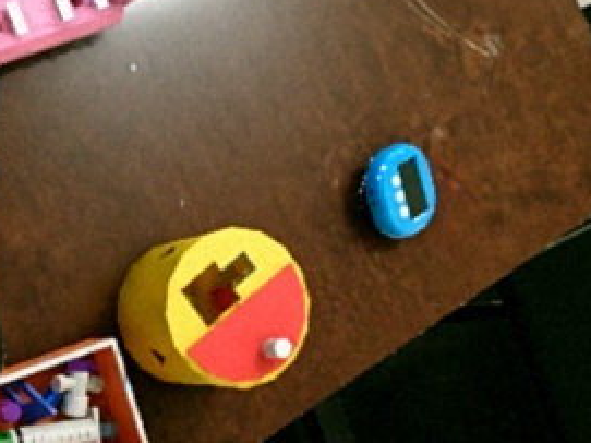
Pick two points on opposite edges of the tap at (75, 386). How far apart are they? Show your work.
Actual size ≈ 4.4 cm
Edges: (61, 410), (92, 360)
Size in the image = √((92 − 61)² + (410 − 360)²) = 59 px
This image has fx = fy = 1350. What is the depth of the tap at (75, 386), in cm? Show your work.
Distance = focal length × actual size / size in the image = 1350 × 4.4 / 59 = 100.7 cm
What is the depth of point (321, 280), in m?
1.14
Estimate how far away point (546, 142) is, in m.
1.27
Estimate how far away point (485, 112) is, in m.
1.24
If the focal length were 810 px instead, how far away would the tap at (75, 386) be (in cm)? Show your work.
Distance = focal length × actual size / size in the image = 810 × 4.4 / 59 = 60.4 cm
